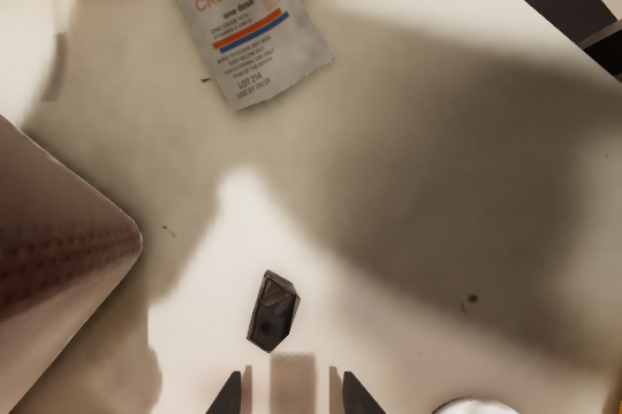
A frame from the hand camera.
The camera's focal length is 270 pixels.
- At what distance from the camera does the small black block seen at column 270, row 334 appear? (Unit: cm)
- 14.6 cm
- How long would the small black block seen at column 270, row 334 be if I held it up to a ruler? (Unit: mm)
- 41 mm
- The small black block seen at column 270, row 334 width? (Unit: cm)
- 2.2 cm
